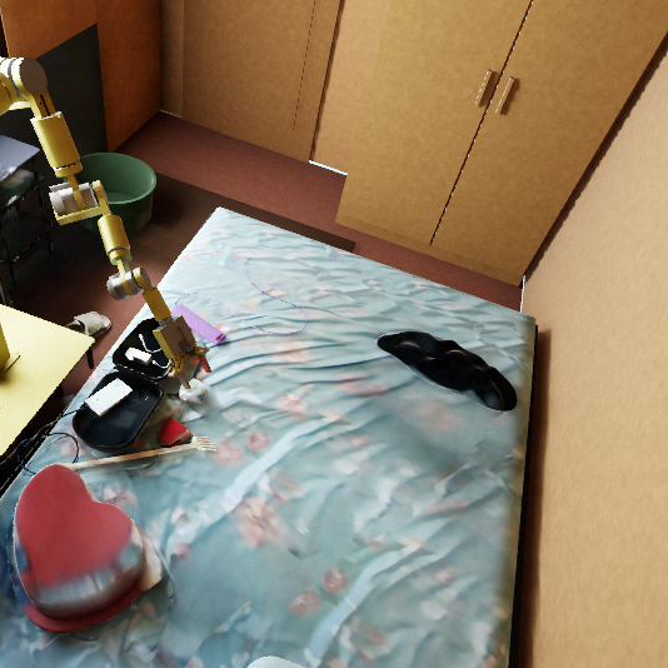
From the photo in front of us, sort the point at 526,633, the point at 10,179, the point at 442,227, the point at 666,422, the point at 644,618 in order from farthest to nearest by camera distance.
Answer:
the point at 442,227
the point at 10,179
the point at 526,633
the point at 666,422
the point at 644,618

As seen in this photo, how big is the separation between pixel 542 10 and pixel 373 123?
0.804 metres

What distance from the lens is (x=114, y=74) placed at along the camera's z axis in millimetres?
3001

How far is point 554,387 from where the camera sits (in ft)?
7.090

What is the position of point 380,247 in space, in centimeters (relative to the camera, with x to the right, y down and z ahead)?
(24.8, -45.8, 317.5)

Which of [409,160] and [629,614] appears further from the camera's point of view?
[409,160]

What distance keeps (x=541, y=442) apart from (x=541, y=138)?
1340 millimetres

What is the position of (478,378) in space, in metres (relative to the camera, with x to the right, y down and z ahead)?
(0.497, 0.154, 2.048)

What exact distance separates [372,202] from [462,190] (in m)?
0.453

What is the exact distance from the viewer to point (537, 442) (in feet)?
6.987

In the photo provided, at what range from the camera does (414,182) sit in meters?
2.912

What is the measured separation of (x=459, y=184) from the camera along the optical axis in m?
2.858

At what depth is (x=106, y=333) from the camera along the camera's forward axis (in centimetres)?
239.5

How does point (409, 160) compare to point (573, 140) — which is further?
point (409, 160)

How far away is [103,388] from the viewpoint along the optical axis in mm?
1728

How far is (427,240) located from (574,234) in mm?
754

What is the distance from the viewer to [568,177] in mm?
2694

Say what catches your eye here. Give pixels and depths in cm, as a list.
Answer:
- white power bank [101,397]: 170.4 cm
- dark red rounded block [173,430]: 170.5 cm
- red heart cushion [80,578]: 132.4 cm
- black open case [104,438]: 164.5 cm
- dark clothes [465,369]: 204.4 cm
